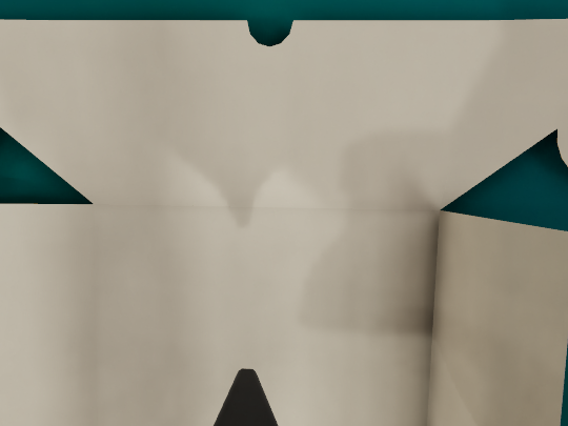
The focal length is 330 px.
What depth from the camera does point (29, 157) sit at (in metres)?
0.125

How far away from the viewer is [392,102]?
126 millimetres

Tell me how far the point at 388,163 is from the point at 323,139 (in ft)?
0.089

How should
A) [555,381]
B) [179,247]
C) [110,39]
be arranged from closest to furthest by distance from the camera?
[555,381]
[110,39]
[179,247]

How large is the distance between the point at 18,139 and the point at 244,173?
88 mm

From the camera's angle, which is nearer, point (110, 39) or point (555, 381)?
point (555, 381)

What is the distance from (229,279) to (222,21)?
9.6cm

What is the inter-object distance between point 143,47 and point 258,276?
0.096m

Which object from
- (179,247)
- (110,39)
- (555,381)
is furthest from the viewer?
(179,247)

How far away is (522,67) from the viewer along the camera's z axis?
124mm

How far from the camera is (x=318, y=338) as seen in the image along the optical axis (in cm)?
14.2

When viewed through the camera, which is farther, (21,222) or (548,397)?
(21,222)

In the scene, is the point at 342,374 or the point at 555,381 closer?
the point at 555,381

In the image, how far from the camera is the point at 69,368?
130 millimetres

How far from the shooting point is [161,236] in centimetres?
13.1

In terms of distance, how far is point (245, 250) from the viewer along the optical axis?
13.5 cm

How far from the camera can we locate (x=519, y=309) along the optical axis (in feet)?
0.315

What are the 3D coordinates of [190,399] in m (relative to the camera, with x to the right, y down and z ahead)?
(-0.040, 0.079, 0.138)

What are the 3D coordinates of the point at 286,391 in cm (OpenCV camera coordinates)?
(0.0, 7.5, 14.2)

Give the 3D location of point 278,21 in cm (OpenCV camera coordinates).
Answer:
(-0.3, -7.6, 13.1)

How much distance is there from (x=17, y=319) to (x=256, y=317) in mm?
98

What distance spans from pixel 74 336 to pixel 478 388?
14.8cm

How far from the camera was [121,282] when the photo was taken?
0.430 ft
